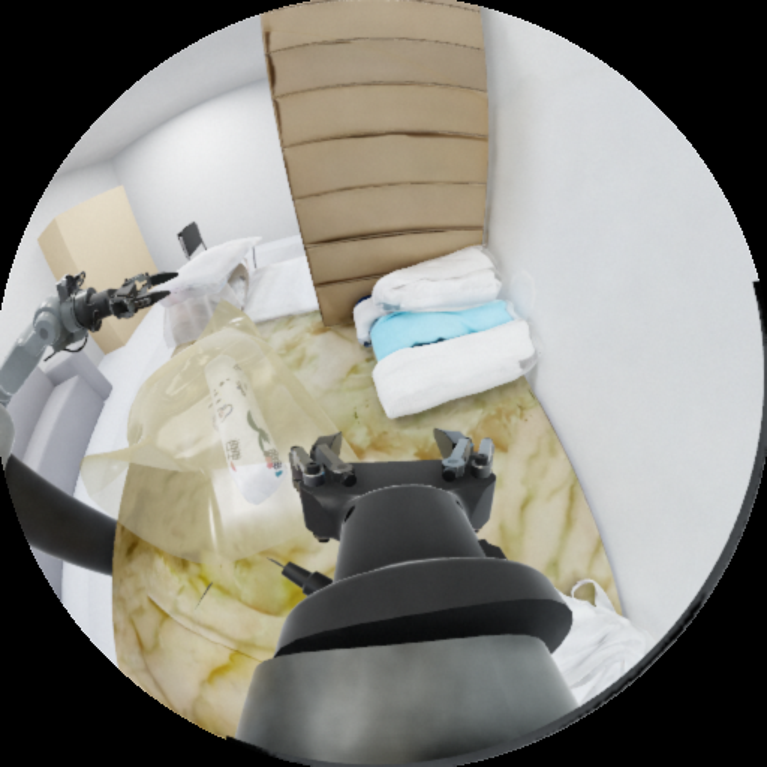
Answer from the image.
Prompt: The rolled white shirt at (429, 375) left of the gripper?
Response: no

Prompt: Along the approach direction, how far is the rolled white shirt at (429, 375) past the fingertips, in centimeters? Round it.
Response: 11 cm

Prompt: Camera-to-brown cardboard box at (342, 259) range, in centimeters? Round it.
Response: 41 cm

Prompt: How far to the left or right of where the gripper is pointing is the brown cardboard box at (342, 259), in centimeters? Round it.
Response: 7 cm to the left

